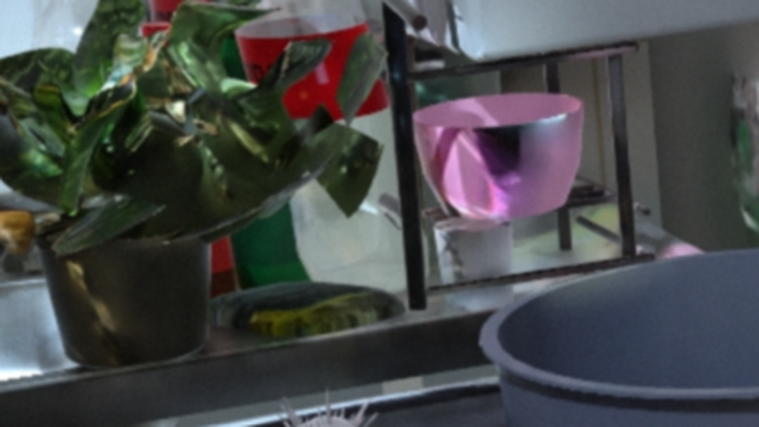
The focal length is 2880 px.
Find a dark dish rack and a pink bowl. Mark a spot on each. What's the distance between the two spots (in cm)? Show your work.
Dark dish rack: at (393, 33), depth: about 211.5 cm
Pink bowl: at (504, 146), depth: about 217.4 cm
Offset across the image: about 11.6 cm
Depth offset = 217.4 - 211.5 = 5.9 cm
Total distance = sqrt(offset across the image^2 + depth offset^2) = sqrt(11.6^2 + 5.9^2) = 13.0 cm
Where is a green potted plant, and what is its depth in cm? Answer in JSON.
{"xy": [59, 117], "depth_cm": 203.7}
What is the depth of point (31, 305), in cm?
245.3
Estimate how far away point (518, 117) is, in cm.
229.7
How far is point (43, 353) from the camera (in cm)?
245.5
